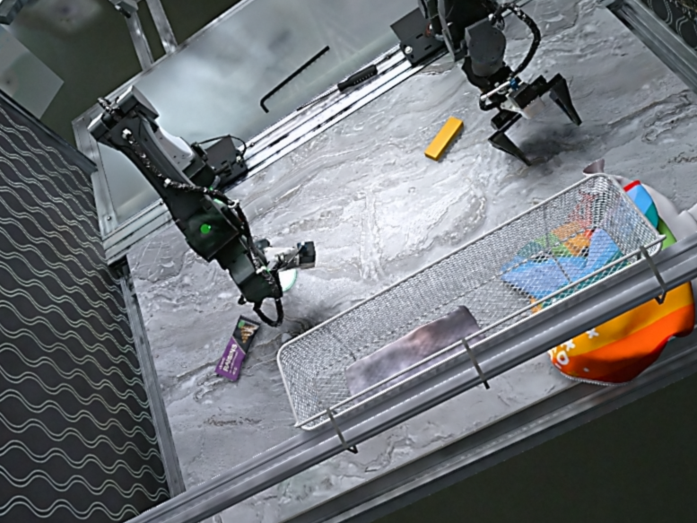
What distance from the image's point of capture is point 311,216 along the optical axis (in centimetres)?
120.8

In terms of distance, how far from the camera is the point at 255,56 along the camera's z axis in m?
1.456

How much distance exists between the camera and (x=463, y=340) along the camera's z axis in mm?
567

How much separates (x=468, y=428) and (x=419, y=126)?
596 millimetres

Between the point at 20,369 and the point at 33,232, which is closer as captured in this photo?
the point at 20,369

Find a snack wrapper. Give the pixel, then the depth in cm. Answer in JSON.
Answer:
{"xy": [249, 327], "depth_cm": 113.7}

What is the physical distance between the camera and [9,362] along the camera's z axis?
0.870 meters

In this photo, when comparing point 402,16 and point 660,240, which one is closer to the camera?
point 660,240

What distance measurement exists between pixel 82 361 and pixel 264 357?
339 mm

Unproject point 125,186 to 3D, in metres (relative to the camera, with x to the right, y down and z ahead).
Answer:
(-0.554, -0.186, 1.433)

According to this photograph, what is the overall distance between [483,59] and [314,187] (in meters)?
0.421

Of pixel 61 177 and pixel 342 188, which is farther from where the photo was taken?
pixel 61 177

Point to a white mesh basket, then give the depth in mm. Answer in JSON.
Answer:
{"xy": [653, 249], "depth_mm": 588}

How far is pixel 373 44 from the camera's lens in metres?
1.336

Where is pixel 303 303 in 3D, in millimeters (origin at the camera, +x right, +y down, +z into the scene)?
(-88, 83, 1131)

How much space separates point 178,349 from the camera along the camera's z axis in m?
1.184

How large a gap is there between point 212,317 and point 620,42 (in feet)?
3.004

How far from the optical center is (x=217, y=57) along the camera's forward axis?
1.502 meters

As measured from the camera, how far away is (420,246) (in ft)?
3.607
